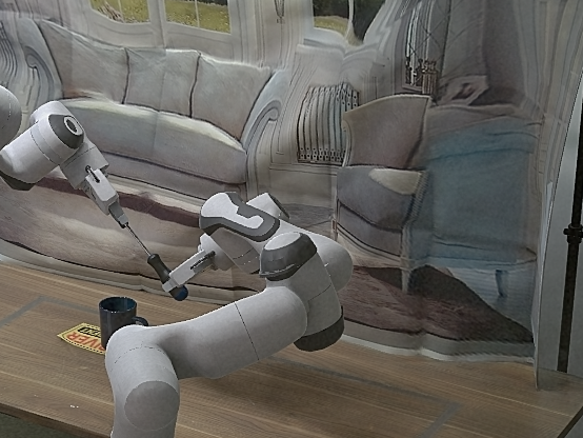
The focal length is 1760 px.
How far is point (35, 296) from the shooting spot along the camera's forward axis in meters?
4.103

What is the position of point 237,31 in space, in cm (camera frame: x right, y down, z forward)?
(-11.9, -41.3, 386.2)

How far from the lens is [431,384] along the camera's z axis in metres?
3.750

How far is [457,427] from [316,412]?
11.41 inches

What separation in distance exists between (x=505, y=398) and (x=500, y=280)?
253 millimetres

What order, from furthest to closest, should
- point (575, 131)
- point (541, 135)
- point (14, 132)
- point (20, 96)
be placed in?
point (575, 131)
point (20, 96)
point (541, 135)
point (14, 132)

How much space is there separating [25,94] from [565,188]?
4.635 feet

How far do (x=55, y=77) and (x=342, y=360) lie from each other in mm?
963

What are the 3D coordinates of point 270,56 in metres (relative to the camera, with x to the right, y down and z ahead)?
(-0.045, -0.357, 3.857)

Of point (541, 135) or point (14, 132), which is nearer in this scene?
point (14, 132)

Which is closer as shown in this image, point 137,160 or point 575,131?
point 137,160

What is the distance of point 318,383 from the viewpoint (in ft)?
12.265

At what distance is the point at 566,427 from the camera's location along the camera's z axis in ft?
11.819

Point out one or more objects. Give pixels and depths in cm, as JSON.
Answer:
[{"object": "yellow bumper sticker", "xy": [86, 340], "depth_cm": 389.2}]

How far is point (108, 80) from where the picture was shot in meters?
4.050

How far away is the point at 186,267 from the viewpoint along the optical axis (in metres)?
3.516

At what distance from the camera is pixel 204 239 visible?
3.573 m

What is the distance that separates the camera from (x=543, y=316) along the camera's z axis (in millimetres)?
4684
